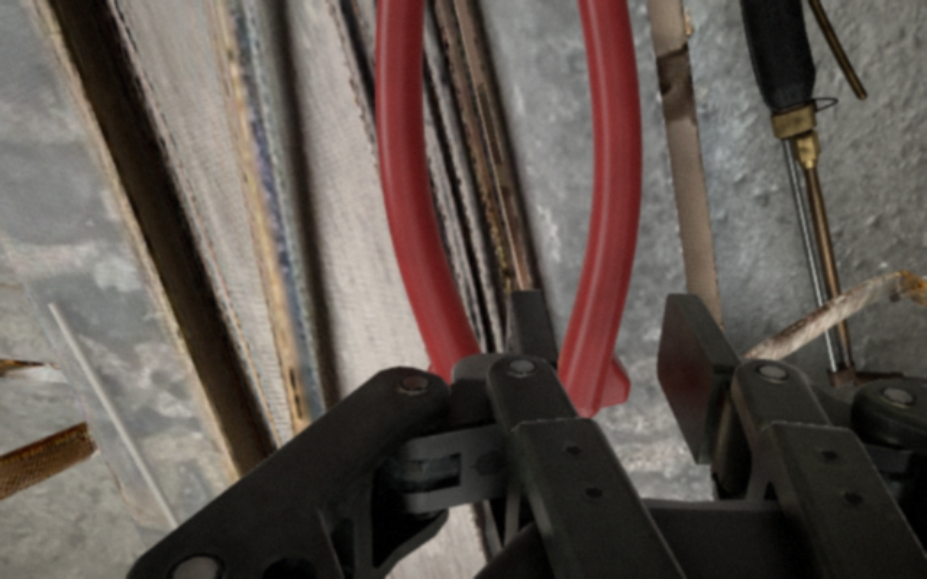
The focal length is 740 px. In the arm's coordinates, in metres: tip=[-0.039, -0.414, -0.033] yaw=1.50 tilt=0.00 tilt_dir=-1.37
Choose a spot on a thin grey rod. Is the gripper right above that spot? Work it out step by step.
Thin grey rod: pixel (126, 437)
Where the gripper would land: (589, 305)
Gap right in the picture ≈ -0.131 m
Gap up in the picture ≈ -0.053 m
Picture right, in the arm's axes = (cos(yaw), sin(yaw)) = (cos(1.50), sin(1.50)) = (0.071, 0.997)
Picture up, in the arm's axes = (-sin(yaw), cos(yaw)) = (-0.997, 0.071)
Move = gap right × picture right + gap up × picture up = -0.131 × (0.071, 0.997) + (-0.053) × (-0.997, 0.071) = (0.044, -0.134) m
Goal = tip + move = (-0.039, -0.414) + (0.044, -0.134) = (0.005, -0.548) m
Length of the move = √(0.044² + (-0.134)²) = 0.141 m
Lined up (within 0.02 m)? 0.141 ≥ 0.02, so no
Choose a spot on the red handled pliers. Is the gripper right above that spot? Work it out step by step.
Red handled pliers: pixel (604, 32)
Where the gripper would land: (589, 305)
Gap right in the picture ≈ -0.003 m
Gap up in the picture ≈ 0.065 m
Picture right, in the arm's axes = (cos(yaw), sin(yaw)) = (cos(1.50), sin(1.50)) = (0.071, 0.997)
Picture up, in the arm's axes = (-sin(yaw), cos(yaw)) = (-0.997, 0.071)
Move = gap right × picture right + gap up × picture up = -0.003 × (0.071, 0.997) + 0.065 × (-0.997, 0.071) = (-0.065, 0.002) m
Goal = tip + move = (-0.039, -0.414) + (-0.065, 0.002) = (-0.104, -0.412) m
Length of the move = √((-0.065)² + 0.002²) = 0.065 m
Lined up (within 0.02 m)? 0.065 ≥ 0.02, so no
